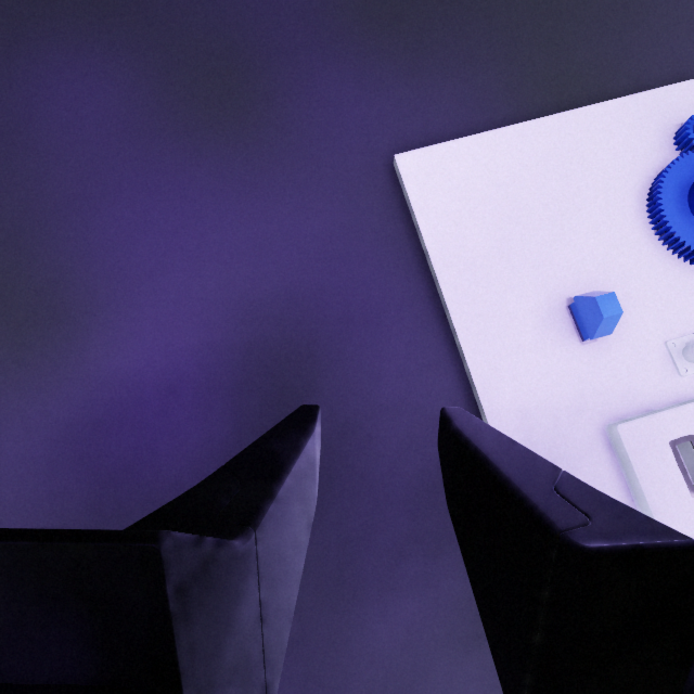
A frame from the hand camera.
Question: In this image, how far are the gripper's fingertips from point <112, 131> in metres?
Answer: Around 0.247 metres.

Question: For alignment with the small blue block near <600, 308>, what lateral step should the arm take in metres?
Answer: Right by 0.099 metres.

Question: Up-down offset from the TCP line to point <564, 269>, per the wrist camera in metres?
Answer: Up by 0.006 metres.

Question: How close are the fingertips to point <74, 149>, distance-wise in metres?
Answer: Around 0.252 metres.

Question: Is the gripper currently to the right of point <564, 269>, so that it must move left?
Answer: No.

Question: How much more forward travel do the fingers need to be level with the small blue block near <600, 308> in metres?
Answer: Around 0.104 metres.

